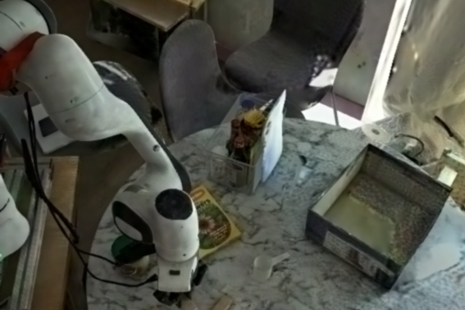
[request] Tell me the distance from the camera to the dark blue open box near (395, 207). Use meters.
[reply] The depth is 1.60 m.
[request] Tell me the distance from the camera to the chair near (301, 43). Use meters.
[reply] The depth is 2.49 m.
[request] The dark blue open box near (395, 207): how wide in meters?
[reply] I'd put it at 0.30 m.
